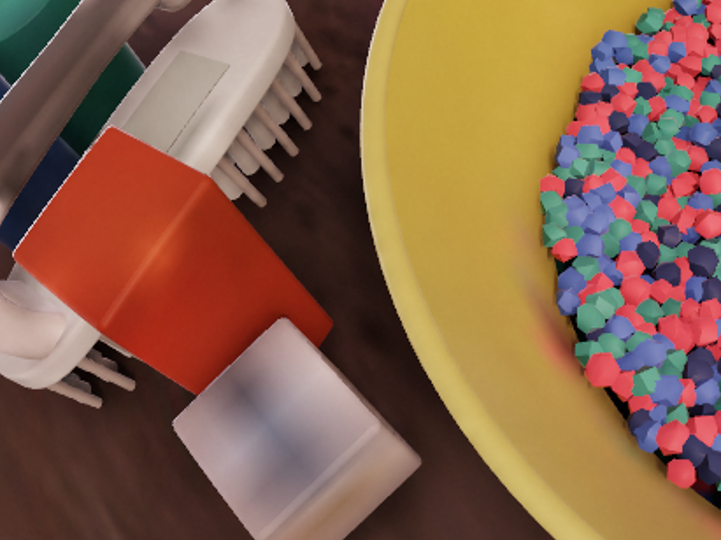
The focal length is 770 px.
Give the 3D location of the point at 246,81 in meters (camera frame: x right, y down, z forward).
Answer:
(-0.026, -0.042, 0.168)

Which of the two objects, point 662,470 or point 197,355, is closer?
point 662,470

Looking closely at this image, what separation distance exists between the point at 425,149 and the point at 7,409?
13.8 cm

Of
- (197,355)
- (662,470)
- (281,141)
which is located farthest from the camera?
(281,141)

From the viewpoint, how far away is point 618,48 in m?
0.146

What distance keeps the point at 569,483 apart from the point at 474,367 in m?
0.017

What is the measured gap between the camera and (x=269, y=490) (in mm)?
124

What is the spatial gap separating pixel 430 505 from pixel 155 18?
178 millimetres

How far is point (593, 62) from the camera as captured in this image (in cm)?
14.6

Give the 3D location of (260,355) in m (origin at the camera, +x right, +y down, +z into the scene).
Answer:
(-0.018, 0.015, 0.135)

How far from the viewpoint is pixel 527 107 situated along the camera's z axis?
5.35 inches

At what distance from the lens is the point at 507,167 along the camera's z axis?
12.9 cm

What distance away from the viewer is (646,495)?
0.092m

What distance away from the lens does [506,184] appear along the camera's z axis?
0.127m

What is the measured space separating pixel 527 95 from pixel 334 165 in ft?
0.206

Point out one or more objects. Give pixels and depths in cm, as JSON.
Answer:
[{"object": "white scrub brush", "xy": [62, 72], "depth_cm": 13.9}]

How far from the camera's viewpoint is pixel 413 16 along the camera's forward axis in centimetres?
11.4
